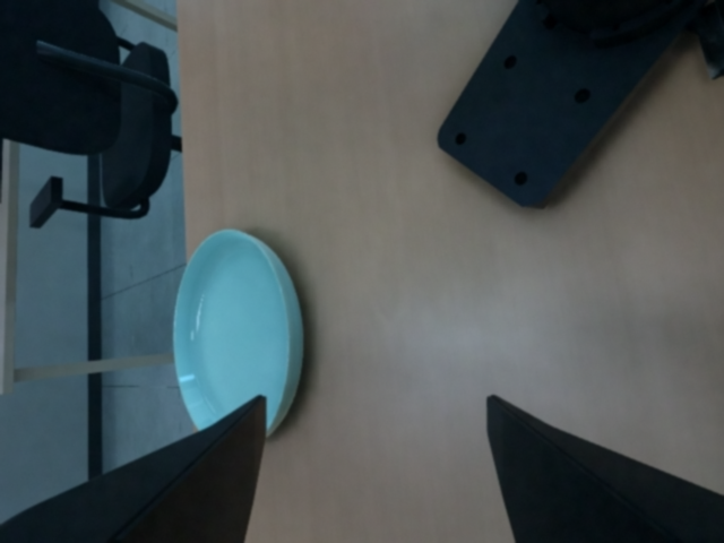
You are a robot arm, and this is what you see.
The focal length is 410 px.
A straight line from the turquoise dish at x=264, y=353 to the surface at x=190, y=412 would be 4.2 in long.
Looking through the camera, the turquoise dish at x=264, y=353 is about 13.2 in away.
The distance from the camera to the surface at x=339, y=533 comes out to 10.8 in.
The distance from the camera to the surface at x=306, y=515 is 11.7 in.
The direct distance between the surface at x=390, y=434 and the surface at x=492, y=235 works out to 5.3 in.
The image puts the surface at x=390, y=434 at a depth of 9.8 in.
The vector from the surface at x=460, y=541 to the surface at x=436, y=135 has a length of 8.7 in.
